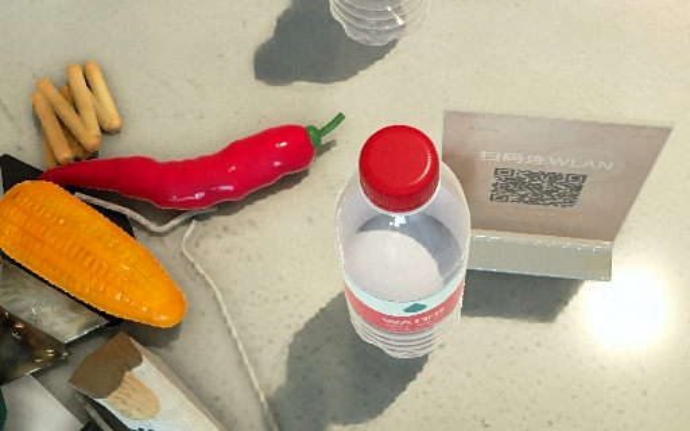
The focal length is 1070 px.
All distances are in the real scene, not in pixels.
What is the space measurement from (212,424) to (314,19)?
10.29 inches

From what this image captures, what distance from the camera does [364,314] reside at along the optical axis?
20.68 inches

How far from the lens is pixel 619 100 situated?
2.081 ft

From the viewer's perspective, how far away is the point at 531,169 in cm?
51.3

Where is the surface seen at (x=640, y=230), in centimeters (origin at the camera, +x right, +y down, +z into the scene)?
(16.8, 0.9, 60.5)

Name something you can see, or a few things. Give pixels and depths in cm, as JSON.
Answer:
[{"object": "beige sign", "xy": [563, 164], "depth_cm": 50.4}, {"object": "yellow toy corn cob", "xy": [47, 230], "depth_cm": 57.5}, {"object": "clear water bottle", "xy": [394, 257], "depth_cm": 44.0}, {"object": "red chili pepper", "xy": [179, 178], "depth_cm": 60.3}, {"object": "toy fries", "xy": [59, 115], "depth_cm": 63.7}]

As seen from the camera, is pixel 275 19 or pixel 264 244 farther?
pixel 275 19

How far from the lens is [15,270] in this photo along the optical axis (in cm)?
61.1

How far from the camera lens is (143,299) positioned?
0.572 metres

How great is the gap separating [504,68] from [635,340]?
181 millimetres

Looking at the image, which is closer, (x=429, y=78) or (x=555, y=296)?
(x=555, y=296)

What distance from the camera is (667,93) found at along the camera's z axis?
634 millimetres

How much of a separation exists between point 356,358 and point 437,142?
139mm

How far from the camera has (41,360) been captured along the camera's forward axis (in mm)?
591

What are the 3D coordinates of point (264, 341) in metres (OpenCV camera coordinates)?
(-0.045, 0.071, 0.597)

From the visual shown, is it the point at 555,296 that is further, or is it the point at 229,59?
the point at 229,59

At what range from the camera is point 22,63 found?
66.9 centimetres

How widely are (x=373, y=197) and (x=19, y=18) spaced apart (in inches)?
14.49
